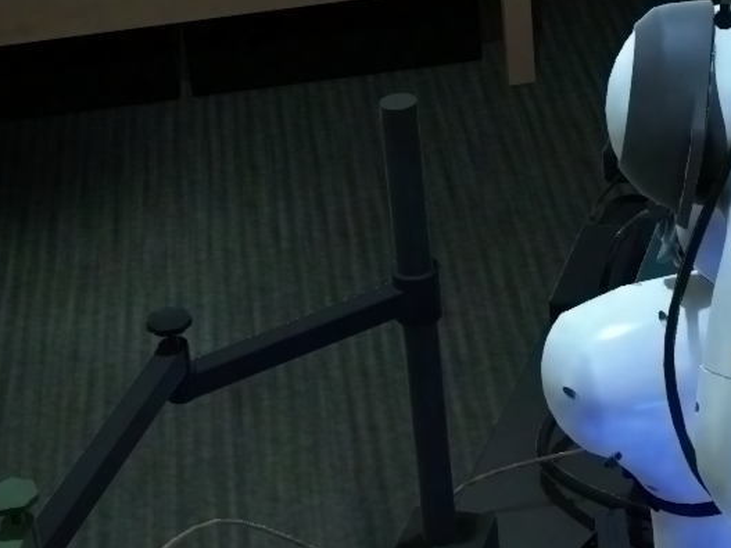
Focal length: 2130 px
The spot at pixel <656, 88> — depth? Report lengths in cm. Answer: approx. 105 centimeters
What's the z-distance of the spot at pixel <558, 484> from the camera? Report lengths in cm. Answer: approx. 193 centimeters
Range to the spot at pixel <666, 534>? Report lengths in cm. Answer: approx. 144 centimeters
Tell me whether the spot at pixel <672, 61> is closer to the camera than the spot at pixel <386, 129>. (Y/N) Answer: Y
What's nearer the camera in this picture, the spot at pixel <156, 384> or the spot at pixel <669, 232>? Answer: the spot at pixel <669, 232>
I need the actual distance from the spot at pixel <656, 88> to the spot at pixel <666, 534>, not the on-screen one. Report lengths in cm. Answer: approx. 47 centimeters
